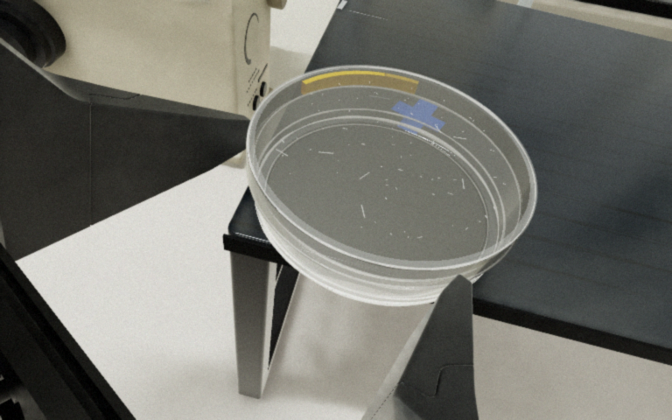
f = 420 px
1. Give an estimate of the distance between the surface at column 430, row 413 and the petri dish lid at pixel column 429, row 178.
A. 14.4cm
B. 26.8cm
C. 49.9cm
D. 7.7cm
D
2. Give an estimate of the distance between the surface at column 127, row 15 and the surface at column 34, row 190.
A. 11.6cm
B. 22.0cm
B
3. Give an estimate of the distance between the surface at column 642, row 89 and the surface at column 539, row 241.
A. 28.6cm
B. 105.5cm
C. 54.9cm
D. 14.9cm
D
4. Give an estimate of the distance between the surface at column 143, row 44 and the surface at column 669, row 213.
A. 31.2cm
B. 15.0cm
A
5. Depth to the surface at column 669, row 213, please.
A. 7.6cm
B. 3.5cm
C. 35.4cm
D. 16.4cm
D
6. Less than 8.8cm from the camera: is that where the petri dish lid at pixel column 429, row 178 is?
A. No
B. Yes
A
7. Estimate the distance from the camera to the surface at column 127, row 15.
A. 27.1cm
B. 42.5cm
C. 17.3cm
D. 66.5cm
A
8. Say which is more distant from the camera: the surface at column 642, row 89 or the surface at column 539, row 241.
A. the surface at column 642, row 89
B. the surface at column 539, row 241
A
